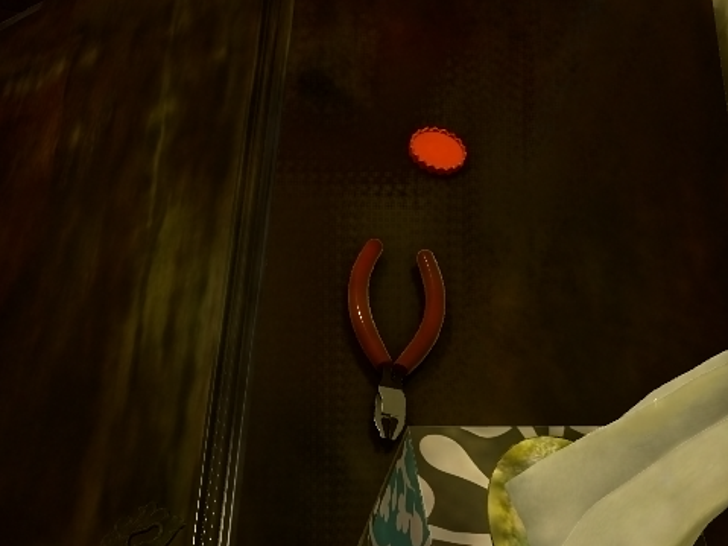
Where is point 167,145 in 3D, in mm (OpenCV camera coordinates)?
(-111, -72, 1002)

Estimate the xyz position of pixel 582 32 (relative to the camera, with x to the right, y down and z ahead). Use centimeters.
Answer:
(13.4, -14.7, 108.5)

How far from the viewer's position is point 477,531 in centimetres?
66.0

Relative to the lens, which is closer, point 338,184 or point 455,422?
point 455,422

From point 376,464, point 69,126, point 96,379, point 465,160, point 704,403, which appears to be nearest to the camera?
point 704,403

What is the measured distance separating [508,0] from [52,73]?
29.5 cm

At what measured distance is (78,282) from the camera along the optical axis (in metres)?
0.97

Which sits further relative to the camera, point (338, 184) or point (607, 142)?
point (607, 142)

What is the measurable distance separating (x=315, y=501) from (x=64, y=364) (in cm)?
18.7

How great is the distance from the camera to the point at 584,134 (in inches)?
40.28

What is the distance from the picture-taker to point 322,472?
82.2 centimetres

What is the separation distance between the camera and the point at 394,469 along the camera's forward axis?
0.70m

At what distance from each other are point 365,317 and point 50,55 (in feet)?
1.25

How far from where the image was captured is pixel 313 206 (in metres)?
0.94

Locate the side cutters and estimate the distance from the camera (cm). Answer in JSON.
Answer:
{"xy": [380, 361], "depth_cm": 86.2}

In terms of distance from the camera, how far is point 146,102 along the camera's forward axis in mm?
1045

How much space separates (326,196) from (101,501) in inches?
8.23

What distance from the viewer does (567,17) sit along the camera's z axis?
1.09m
